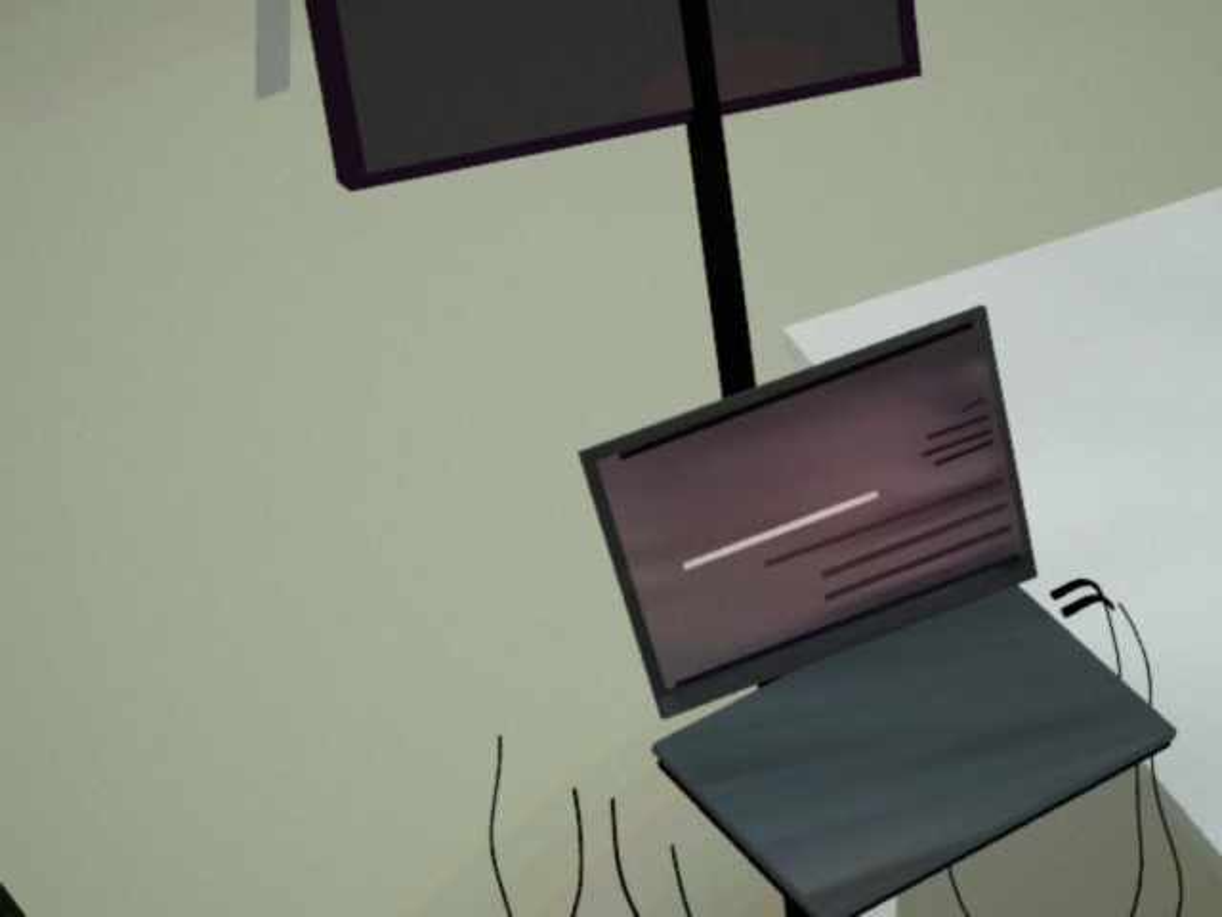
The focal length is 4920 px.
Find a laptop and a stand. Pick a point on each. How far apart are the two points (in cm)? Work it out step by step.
Laptop: at (755, 562), depth ≈ 388.9 cm
Stand: at (736, 331), depth ≈ 385.1 cm
Offset in the image plane ≈ 18.2 cm
Depth offset = 388.9 - 385.1 = 3.8 cm
Total distance = √(offset in the image plane² + depth offset²) = √(18.2² + 3.8²) = 18.6 cm
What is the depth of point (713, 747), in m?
3.87
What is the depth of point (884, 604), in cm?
394.6
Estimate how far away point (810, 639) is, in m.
3.93
